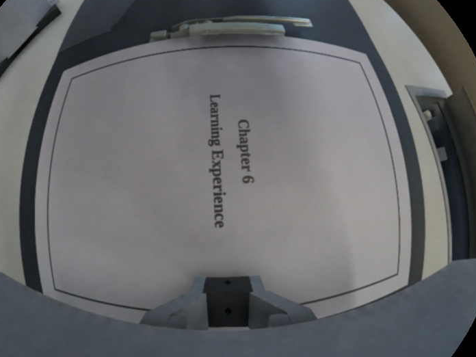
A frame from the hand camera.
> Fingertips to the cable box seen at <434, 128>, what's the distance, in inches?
14.4 inches
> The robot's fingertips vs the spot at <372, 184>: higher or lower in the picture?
lower
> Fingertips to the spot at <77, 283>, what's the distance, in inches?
4.2 inches
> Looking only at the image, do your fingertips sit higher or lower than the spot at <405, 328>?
higher
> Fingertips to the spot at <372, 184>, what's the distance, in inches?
4.5 inches
